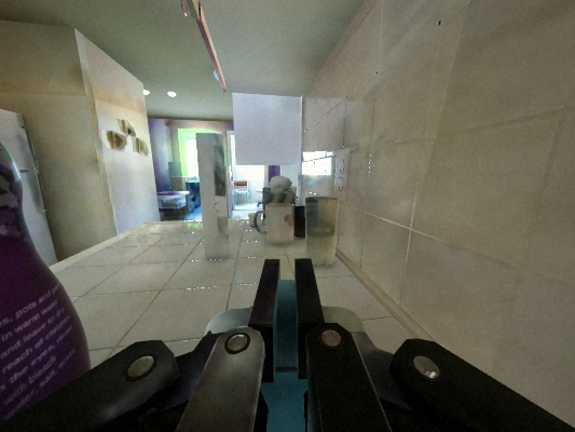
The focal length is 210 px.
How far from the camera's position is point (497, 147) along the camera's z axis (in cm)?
16.5

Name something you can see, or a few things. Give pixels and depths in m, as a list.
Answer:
- greenish-grey cylinder (325,235): 0.414 m
- white mug (276,228): 0.546 m
- tall whitish cylinder (214,157): 0.418 m

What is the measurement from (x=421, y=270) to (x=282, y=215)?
34.5 centimetres

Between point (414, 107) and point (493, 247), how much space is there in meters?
0.178

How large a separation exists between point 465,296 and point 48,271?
321 mm

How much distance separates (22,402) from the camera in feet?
0.350

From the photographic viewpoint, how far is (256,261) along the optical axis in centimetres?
45.1

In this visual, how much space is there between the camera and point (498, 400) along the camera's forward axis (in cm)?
3.6

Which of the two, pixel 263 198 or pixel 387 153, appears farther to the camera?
pixel 263 198

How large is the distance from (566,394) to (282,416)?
0.184m

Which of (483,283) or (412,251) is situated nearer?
(483,283)

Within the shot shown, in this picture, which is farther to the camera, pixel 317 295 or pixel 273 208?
pixel 273 208

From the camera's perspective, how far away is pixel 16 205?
0.106m

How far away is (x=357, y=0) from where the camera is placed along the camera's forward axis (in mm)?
356

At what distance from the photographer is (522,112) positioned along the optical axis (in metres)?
0.149

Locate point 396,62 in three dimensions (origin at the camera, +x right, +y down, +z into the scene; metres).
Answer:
(0.149, -0.209, 0.280)

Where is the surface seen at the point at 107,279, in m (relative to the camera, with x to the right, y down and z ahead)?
(-0.324, 0.114, 0.378)

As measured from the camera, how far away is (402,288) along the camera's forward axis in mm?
280
